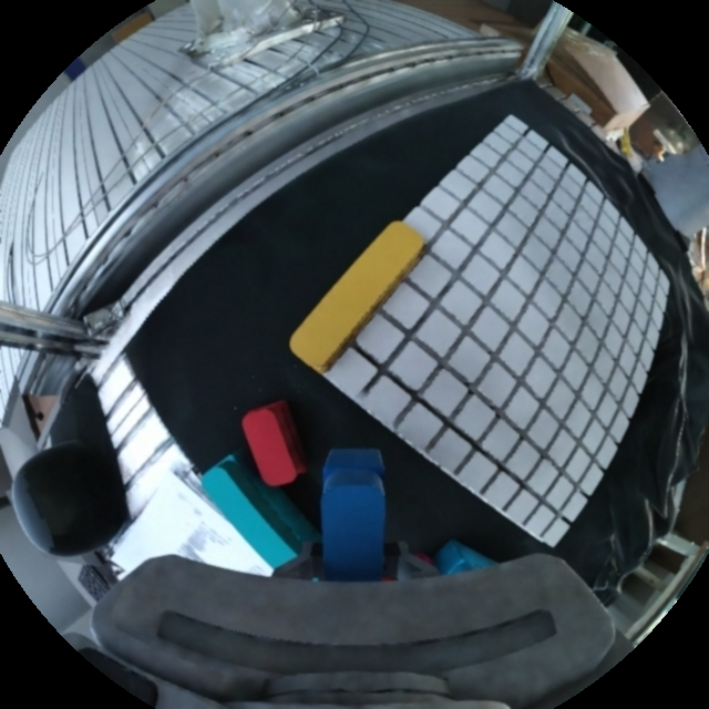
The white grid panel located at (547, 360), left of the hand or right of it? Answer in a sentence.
To center on the white grid panel located at (547, 360), the arm must translate right.
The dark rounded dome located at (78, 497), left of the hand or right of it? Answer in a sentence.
To center on the dark rounded dome located at (78, 497), the arm must translate left.
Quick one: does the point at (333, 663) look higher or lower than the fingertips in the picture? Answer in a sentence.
In the picture, the point at (333, 663) appears lower than the fingertips.
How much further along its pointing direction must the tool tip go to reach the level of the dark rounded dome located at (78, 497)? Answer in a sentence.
Measured along the approach axis, the fingertips are short of the dark rounded dome located at (78, 497) by 3.2 centimetres.
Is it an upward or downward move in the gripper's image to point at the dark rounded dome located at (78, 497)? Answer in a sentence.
From the wrist cam's viewpoint, getting the tool on the dark rounded dome located at (78, 497) means going down.
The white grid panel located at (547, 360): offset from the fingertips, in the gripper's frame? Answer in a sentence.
The TCP reaches the white grid panel located at (547, 360) after a tool-frame translation of 16.9 centimetres to the right, 11.8 centimetres up and 5.5 centimetres forward.
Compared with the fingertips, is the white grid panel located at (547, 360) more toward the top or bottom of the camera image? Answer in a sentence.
The white grid panel located at (547, 360) is nearer the top of the camera image than the fingertips.
